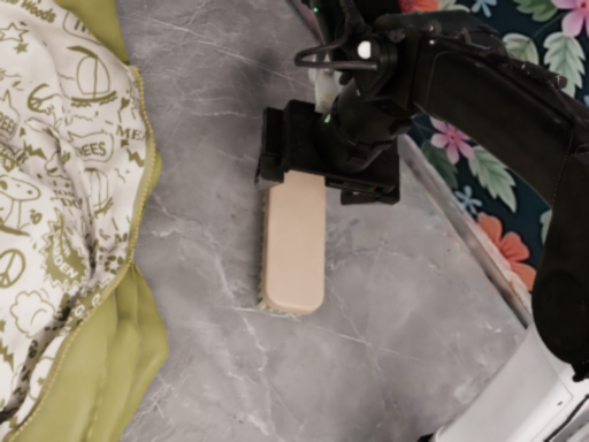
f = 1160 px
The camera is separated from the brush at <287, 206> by 105.6 cm.
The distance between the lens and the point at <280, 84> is 115.6 cm.
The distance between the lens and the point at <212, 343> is 101.9 cm.
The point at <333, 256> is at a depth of 110.2 cm.
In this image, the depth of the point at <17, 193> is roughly 92.8 cm.
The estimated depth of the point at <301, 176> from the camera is 107.5 cm.
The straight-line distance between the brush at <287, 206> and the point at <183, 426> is 21.9 cm.
